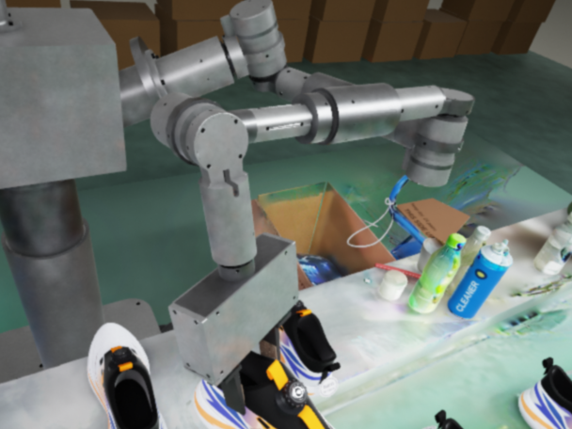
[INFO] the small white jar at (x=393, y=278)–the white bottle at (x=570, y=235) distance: 0.471 m
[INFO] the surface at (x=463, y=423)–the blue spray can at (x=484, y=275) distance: 0.294 m
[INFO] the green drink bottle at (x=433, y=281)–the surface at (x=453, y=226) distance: 0.724 m
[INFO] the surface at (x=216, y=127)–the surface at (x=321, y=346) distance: 0.539 m
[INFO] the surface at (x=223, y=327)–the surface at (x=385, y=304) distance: 0.664 m
